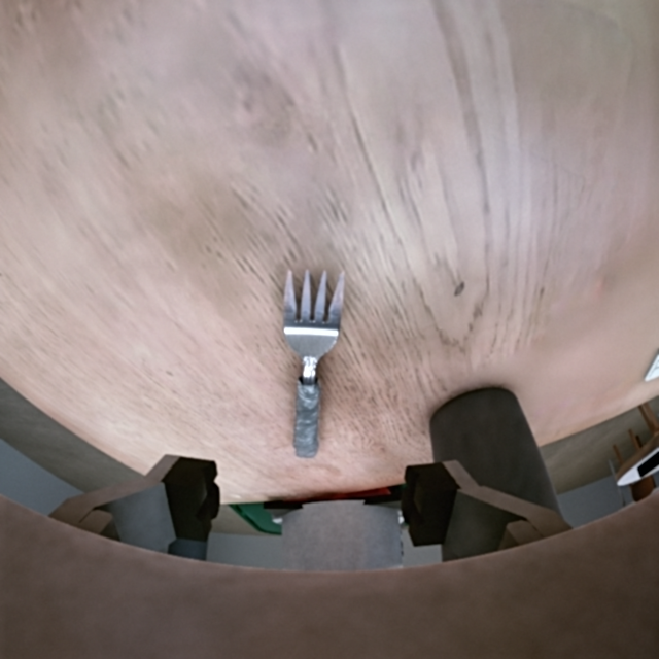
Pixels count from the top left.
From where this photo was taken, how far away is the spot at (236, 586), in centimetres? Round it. 3 cm from the camera.
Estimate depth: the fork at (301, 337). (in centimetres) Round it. It's roughly 16 cm from the lens.
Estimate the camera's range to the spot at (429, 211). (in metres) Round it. Approximately 0.11 m.
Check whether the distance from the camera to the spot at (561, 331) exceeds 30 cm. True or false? false
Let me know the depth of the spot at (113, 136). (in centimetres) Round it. About 9 cm.
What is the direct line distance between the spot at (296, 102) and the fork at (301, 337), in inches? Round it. The distance is about 4 in.
